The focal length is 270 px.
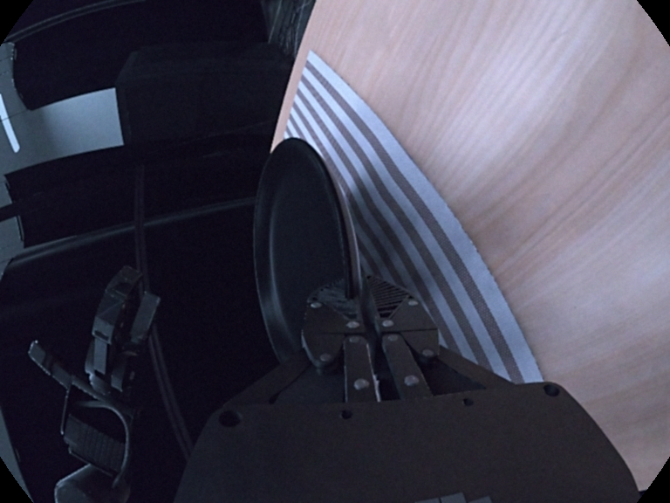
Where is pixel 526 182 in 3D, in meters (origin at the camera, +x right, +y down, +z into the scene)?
(0.114, -0.041, 0.130)

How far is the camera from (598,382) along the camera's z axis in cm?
9.6

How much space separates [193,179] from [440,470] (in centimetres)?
169.6

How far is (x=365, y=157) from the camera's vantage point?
0.251 meters

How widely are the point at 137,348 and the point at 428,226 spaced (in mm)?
382

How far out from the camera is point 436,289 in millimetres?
209

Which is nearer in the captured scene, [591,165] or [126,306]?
[591,165]

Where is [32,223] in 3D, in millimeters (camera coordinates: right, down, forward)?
(-1785, -167, 864)

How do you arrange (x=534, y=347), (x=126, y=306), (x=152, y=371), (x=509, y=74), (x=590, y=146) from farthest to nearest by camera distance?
(x=152, y=371), (x=126, y=306), (x=534, y=347), (x=509, y=74), (x=590, y=146)

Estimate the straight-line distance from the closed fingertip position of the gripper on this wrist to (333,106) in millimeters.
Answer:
217

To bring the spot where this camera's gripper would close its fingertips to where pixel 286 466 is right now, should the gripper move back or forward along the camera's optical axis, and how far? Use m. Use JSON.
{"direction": "back", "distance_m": 0.138}

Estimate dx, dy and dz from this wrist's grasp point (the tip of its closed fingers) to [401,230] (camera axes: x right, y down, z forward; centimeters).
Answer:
(4.9, -4.5, 6.0)

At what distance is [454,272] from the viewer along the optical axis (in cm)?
19.0

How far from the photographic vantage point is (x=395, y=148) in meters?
0.212

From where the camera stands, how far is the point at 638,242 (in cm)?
7.5

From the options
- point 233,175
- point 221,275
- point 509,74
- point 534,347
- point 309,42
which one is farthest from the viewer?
point 233,175

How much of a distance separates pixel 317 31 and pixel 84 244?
4.518 ft

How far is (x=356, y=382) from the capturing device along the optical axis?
6.7cm

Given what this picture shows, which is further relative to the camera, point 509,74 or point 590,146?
point 509,74

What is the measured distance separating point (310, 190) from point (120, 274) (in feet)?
0.748

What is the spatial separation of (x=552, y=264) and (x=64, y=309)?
1388mm

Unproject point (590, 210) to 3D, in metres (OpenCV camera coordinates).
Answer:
(0.137, -0.022, 0.098)

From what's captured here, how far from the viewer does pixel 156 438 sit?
26.31 inches

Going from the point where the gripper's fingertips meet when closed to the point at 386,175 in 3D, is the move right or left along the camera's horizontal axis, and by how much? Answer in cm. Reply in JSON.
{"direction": "right", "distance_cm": 3.7}

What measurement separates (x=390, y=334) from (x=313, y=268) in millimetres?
116

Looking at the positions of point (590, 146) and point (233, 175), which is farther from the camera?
point (233, 175)

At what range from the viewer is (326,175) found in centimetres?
14.0
